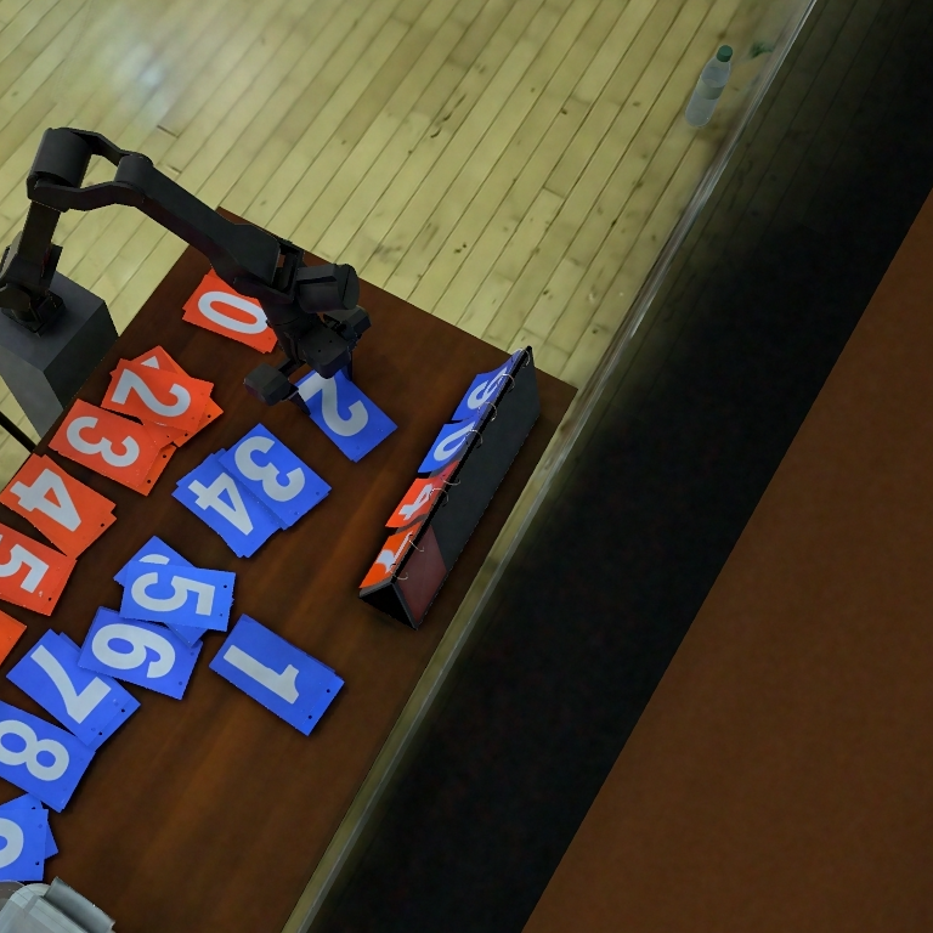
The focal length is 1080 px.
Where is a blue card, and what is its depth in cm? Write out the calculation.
Pixel: (214, 499)
Opposite edges: (192, 473), (262, 543)
Size in pixels = sqrt((262 - 192)^2 + (543 - 473)^2) = 99 px
True size ≈ 13.9 cm
Depth = focal length * true size / size in pixels = 1080 * 13.9 / 99 = 151.6 cm
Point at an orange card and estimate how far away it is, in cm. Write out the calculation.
Pixel: (35, 482)
Opposite edges: (15, 476), (97, 528)
Size in pixels = sqrt((97 - 15)^2 + (528 - 476)^2) = 97 px
True size ≈ 13.7 cm
Depth = focal length * true size / size in pixels = 1080 * 13.7 / 97 = 152.5 cm
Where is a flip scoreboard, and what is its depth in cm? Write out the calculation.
Pixel: (484, 457)
Opposite edges: (381, 612), (532, 347)
Size in pixels = sqrt((532 - 381)^2 + (612 - 347)^2) = 305 px
True size ≈ 39.0 cm
Depth = focal length * true size / size in pixels = 1080 * 39.0 / 305 = 138.1 cm
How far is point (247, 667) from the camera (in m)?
1.360
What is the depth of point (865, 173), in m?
2.586
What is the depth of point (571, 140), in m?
2.616
